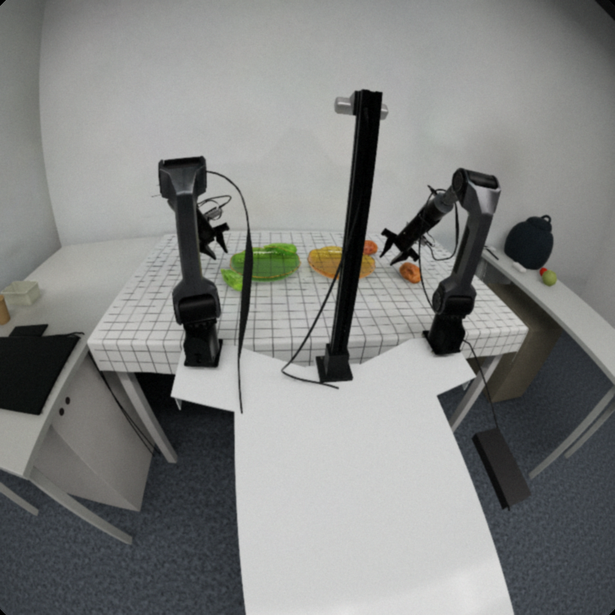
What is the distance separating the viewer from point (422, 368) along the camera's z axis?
671 millimetres

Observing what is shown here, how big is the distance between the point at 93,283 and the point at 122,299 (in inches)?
9.36

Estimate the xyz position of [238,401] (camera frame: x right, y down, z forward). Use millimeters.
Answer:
(-140, 190, 568)

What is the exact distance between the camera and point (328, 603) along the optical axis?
0.26 meters

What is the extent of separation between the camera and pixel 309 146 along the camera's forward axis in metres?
1.17

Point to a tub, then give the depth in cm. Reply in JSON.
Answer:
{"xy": [17, 294], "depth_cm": 73.8}

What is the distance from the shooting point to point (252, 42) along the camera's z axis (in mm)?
873

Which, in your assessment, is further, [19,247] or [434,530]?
[19,247]

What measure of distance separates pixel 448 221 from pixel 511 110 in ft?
2.52

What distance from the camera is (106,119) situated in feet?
3.10

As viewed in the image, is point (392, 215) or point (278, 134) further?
point (392, 215)

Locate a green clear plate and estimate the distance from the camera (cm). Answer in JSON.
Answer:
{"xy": [269, 259], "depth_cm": 109.7}

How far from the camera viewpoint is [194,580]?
69.8cm

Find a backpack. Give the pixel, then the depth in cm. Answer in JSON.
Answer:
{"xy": [530, 237], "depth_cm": 127.6}

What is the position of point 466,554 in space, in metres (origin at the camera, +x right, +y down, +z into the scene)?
(0.253, 0.393, 0.308)

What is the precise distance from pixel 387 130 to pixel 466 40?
2.294 feet

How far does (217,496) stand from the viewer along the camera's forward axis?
1.01 meters

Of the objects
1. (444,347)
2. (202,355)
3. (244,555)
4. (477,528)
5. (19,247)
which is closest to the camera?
(244,555)

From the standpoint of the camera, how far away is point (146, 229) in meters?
1.29

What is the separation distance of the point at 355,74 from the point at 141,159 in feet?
3.38
